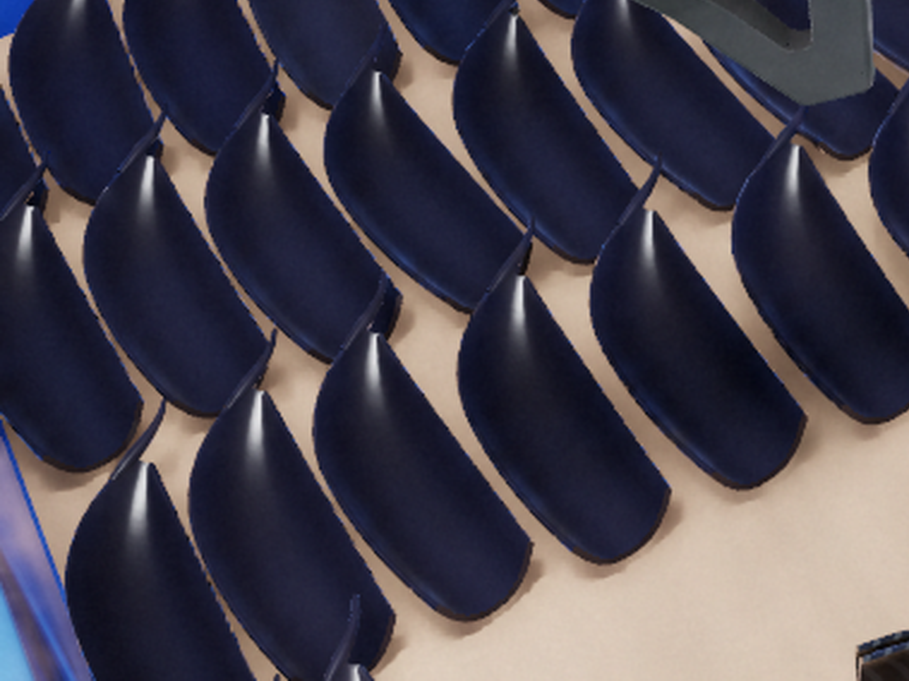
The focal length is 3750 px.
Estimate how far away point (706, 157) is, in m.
1.014
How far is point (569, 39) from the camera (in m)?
1.066
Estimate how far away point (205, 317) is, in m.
0.997
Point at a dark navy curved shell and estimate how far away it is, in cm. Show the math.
Pixel: (195, 317)
Edge pixels: (93, 300), (213, 250)
Span in the image = sqrt((213 - 93)^2 + (300 - 250)^2) = 130 px
Real span ≈ 3.5 cm
Depth = focal length * real span / span in the image = 3750 * 3.5 / 130 = 101.0 cm
